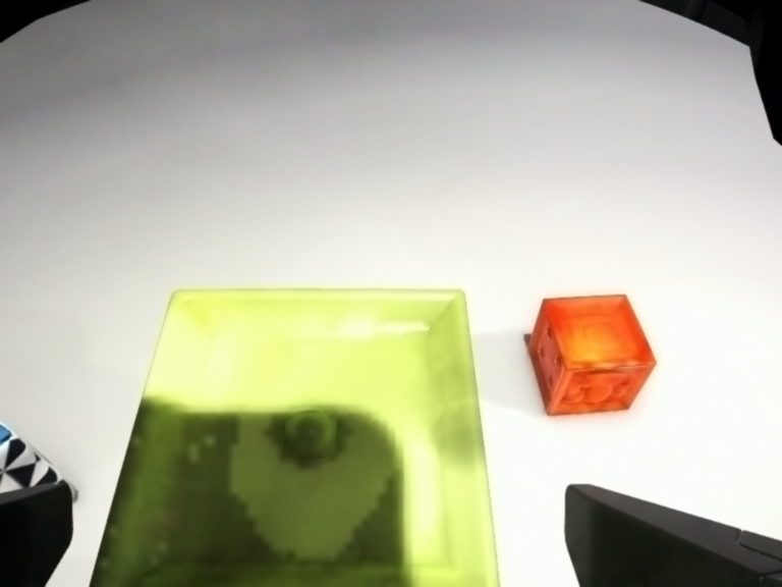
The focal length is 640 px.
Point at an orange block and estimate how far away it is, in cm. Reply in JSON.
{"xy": [570, 360], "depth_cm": 36.6}
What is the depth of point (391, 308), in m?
0.112
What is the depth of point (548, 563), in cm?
34.4
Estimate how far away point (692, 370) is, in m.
0.425
